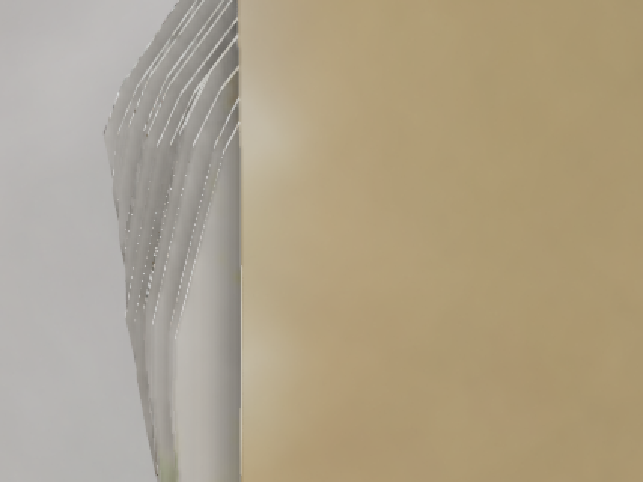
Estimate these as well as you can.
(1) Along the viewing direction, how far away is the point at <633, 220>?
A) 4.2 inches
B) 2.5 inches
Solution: B)
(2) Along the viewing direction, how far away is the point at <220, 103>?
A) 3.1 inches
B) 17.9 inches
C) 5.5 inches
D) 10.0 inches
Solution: A)
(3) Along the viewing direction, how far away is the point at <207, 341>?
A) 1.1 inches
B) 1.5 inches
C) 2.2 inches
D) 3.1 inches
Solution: D)
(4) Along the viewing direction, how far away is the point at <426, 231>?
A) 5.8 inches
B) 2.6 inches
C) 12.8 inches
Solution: B)
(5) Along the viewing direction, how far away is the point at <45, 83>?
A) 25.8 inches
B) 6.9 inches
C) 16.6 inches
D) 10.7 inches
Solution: B)
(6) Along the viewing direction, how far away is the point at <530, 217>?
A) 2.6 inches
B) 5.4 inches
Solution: A)
